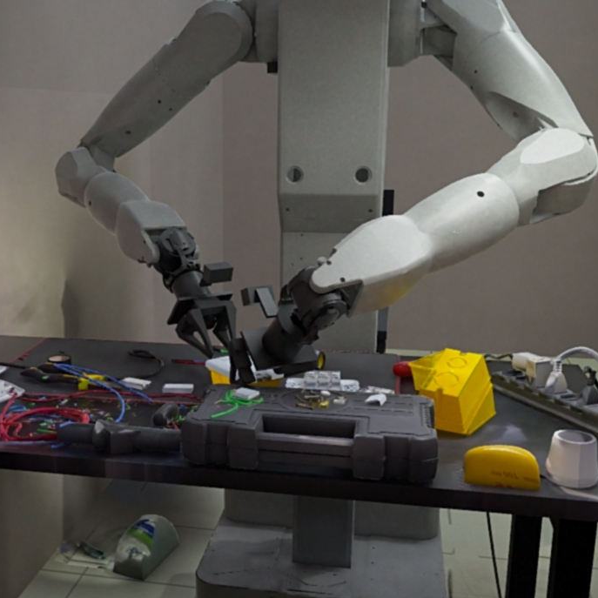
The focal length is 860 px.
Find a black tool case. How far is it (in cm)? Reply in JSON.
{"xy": [295, 440], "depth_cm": 104.4}
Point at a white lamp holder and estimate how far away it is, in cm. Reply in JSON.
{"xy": [574, 453], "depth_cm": 100.3}
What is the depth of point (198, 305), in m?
1.39
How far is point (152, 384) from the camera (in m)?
1.42
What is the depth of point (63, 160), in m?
1.80
